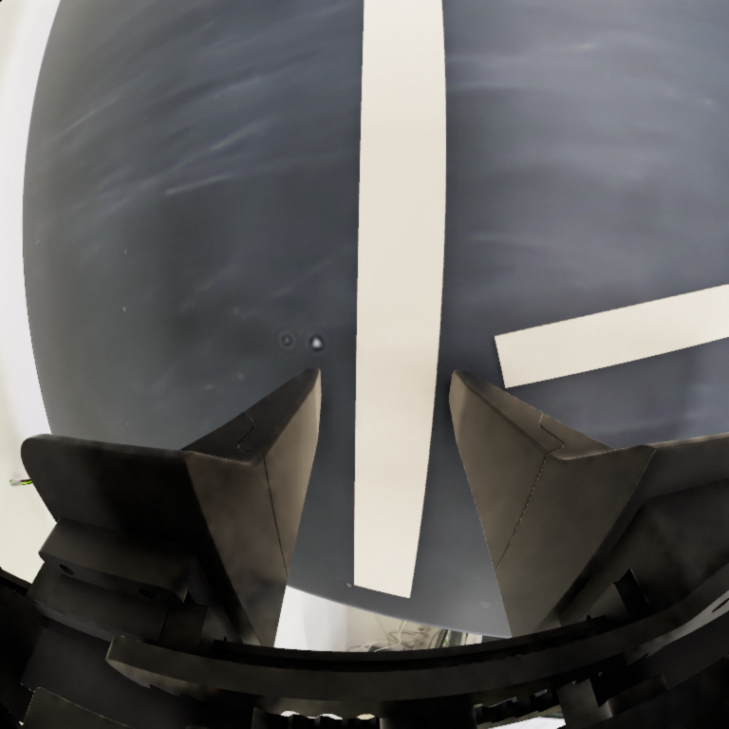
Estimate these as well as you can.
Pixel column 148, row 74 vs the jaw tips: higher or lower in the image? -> higher
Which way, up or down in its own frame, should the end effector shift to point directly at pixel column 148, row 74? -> up
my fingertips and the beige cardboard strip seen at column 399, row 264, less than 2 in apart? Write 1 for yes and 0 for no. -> 1
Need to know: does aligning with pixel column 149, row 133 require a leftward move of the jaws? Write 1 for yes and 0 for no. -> 1
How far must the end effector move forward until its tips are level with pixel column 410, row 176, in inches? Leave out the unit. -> 0.8
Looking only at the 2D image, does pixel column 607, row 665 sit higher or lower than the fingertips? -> lower
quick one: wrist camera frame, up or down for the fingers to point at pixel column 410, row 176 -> up
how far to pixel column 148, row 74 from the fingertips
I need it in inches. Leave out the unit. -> 7.1
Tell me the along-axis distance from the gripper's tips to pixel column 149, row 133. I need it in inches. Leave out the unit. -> 2.6
